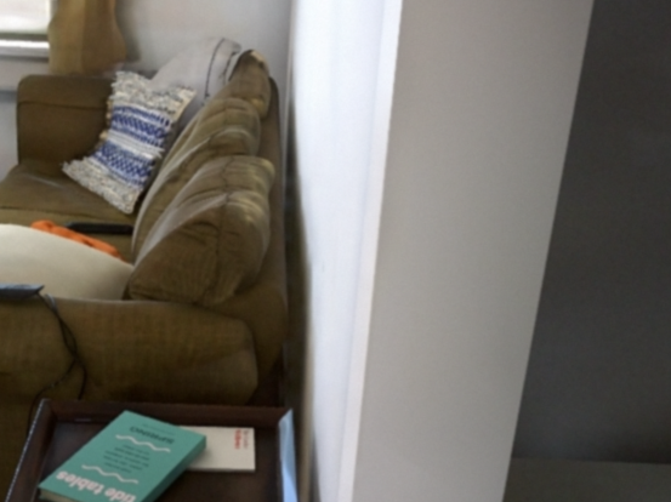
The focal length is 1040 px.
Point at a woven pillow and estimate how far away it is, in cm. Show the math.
Location: (125, 175)
Opposite edges: (97, 193), (156, 91)
Size in the image = √((156 - 97)² + (193 - 91)²) = 118 px
Real size ≈ 39.0 cm
Distance = focal length × real size / size in the image = 1040 × 39.0 / 118 = 343.7 cm
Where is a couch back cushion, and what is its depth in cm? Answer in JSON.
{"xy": [227, 199], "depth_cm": 212.6}
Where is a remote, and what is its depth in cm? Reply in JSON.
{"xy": [23, 291], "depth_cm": 199.2}
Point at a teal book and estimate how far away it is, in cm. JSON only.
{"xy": [119, 481], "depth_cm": 155.3}
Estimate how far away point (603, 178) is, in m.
2.579
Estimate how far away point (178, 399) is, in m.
1.992
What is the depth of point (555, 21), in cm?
84.1
